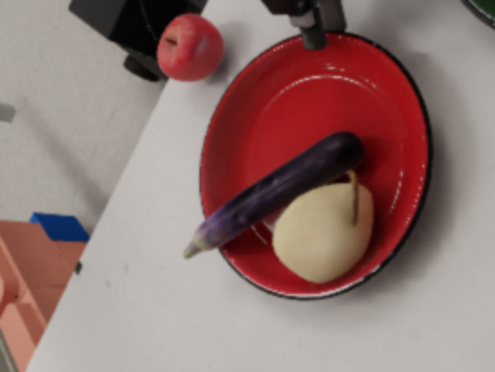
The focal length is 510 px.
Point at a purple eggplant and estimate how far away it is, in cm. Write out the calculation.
Pixel: (251, 209)
Edge pixels: (183, 254), (360, 138)
Size in the image = √((360 - 183)² + (254 - 138)²) = 212 px
Real size ≈ 20.1 cm
Distance from the camera = focal length × real size / size in the image = 510 × 20.1 / 212 = 48.4 cm
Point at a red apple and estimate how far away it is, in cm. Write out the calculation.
Pixel: (184, 60)
Edge pixels: (191, 14), (191, 81)
Size in the image = 81 - 14 = 67 px
Real size ≈ 7.2 cm
Distance from the camera = focal length × real size / size in the image = 510 × 7.2 / 67 = 54.8 cm
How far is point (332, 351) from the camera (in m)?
0.449
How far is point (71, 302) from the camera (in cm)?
71.5
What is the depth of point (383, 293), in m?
0.429
